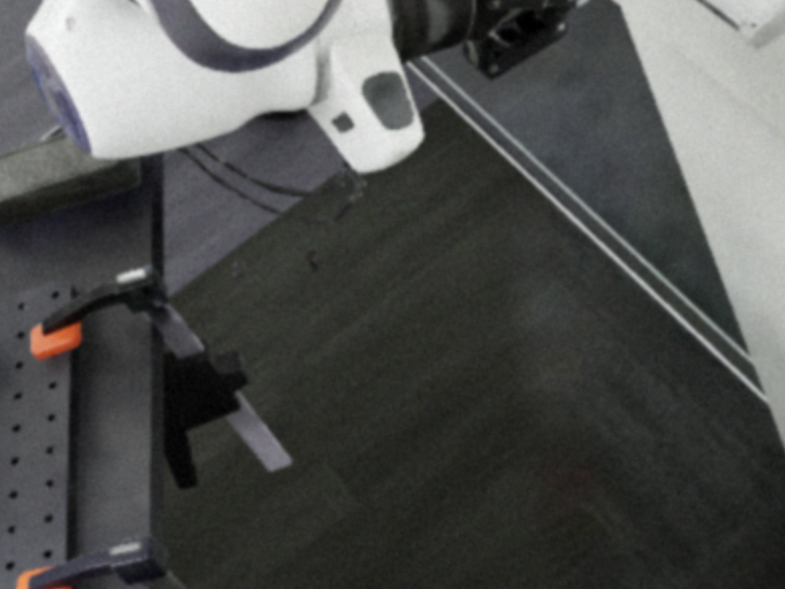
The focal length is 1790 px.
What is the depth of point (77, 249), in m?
1.25
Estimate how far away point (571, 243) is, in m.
2.37
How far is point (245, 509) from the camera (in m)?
2.30
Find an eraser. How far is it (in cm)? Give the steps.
Location: (47, 171)
Edges: (39, 139), (63, 210)
Apparent size = sqrt((63 - 39)^2 + (210 - 139)^2) = 75 px
Physical size: about 5.6 cm
Depth = focal length * physical size / apparent size = 1790 * 5.6 / 75 = 133.7 cm
